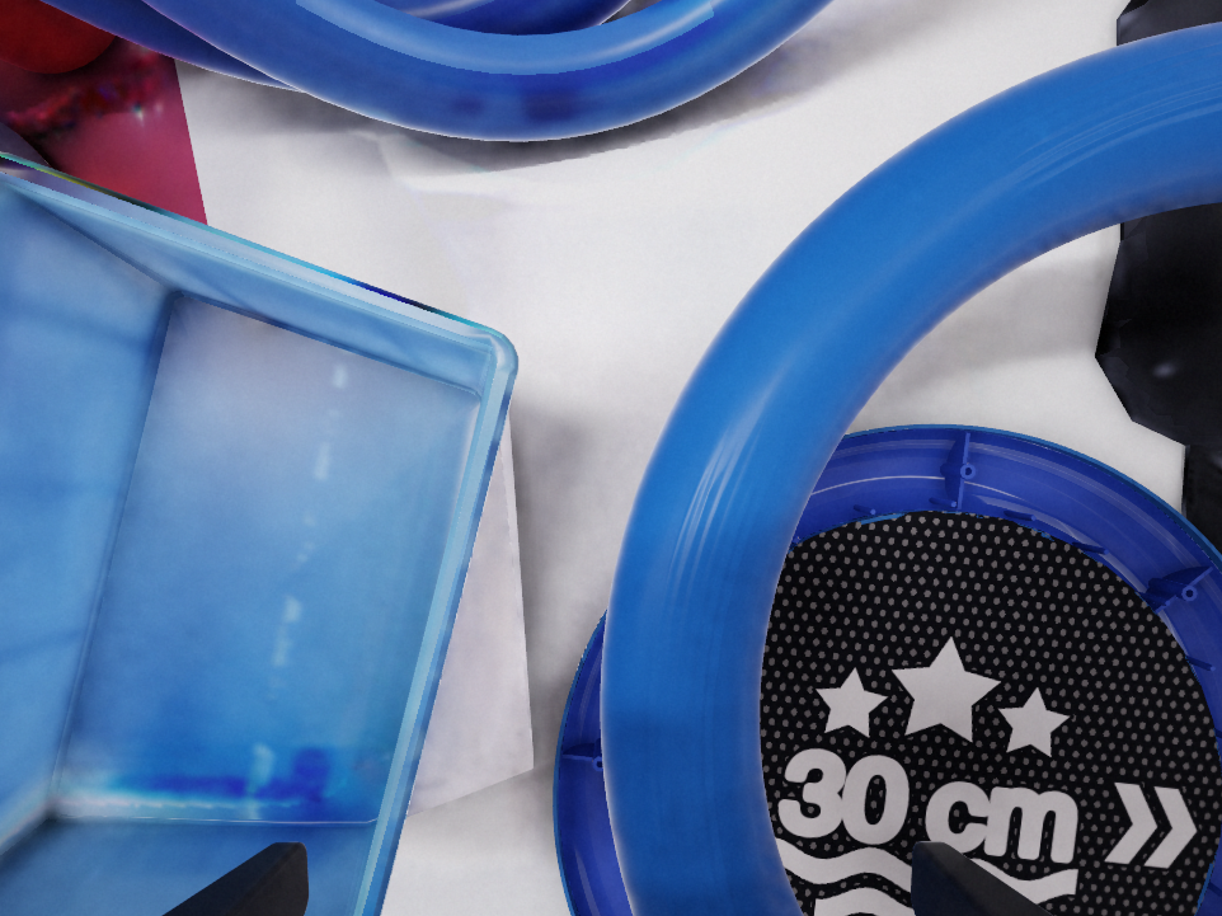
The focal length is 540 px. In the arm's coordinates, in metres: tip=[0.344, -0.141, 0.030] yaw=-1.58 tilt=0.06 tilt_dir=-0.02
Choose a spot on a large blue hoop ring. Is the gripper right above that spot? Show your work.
Large blue hoop ring: pixel (385, 59)
Where the gripper would land: (613, 735)
Gap right in the image ≈ -0.076 m
Gap up in the image ≈ 0.189 m
Image right, in the arm's axes = (cos(yaw), sin(yaw)) = (cos(-1.58), sin(-1.58)) = (-0.009, -1.000)
Image up, in the arm's axes = (-sin(yaw), cos(yaw)) = (1.000, -0.009)
Move = gap right × image right + gap up × image up = -0.076 × (-0.009, -1.000) + 0.189 × (1.000, -0.009) = (0.190, 0.074) m
Target = tip + move = (0.344, -0.141) + (0.190, 0.074) = (0.534, -0.067) m
Length of the move = √(0.190² + 0.074²) = 0.204 m
Lined up (within 0.02 m)? 0.204 ≥ 0.02, so no
